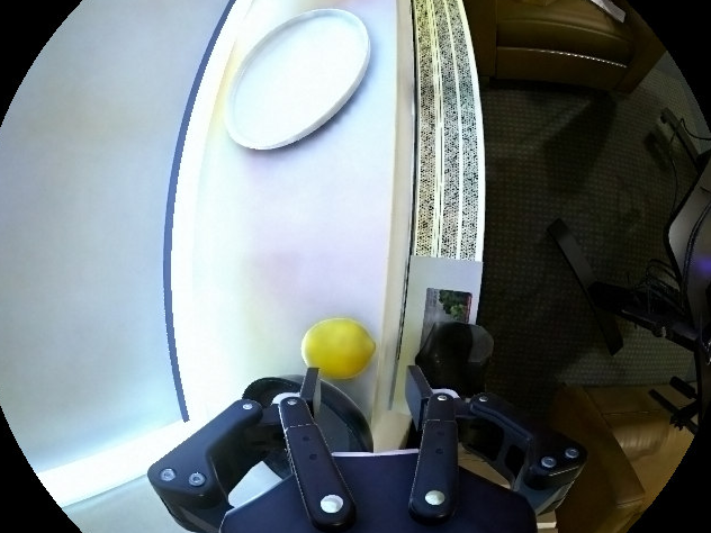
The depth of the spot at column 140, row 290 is 13.3 inches.
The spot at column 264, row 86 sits 13.0 inches from the camera.
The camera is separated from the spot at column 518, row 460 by 2.8 inches.
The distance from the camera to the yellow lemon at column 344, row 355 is 9.1 inches.
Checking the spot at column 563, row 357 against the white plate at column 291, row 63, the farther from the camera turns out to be the spot at column 563, row 357.
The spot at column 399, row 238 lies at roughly 15.3 inches from the camera.
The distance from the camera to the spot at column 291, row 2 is 12.6 inches.
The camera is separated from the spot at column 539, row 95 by 30.0 inches.
